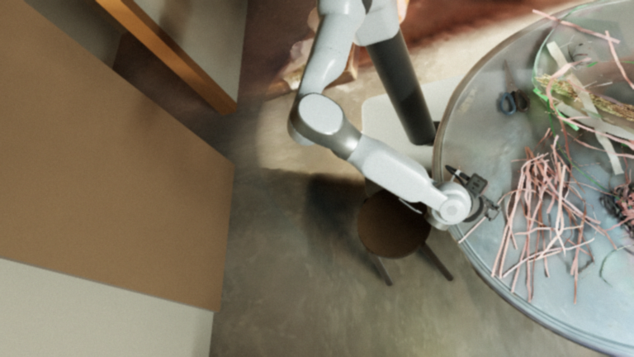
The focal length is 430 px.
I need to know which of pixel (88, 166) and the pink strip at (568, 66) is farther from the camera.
pixel (88, 166)
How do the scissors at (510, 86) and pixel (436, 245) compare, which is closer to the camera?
the scissors at (510, 86)
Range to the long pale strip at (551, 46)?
about 1.30m
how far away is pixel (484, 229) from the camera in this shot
about 1.18m
